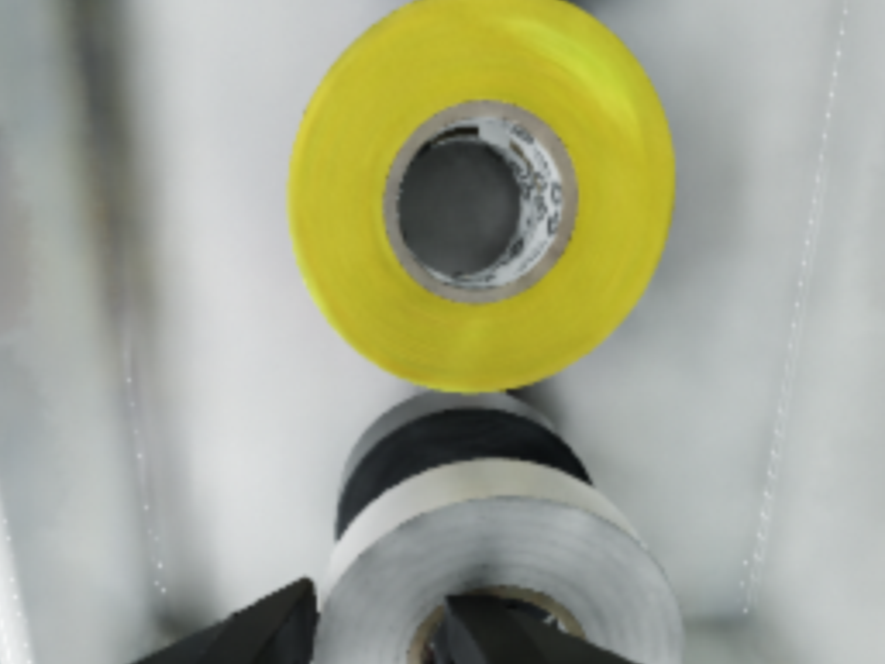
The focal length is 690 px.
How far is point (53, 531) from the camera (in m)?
0.165
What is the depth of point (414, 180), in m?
0.168
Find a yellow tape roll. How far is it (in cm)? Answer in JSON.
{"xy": [494, 49], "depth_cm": 12.6}
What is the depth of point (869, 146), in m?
0.157
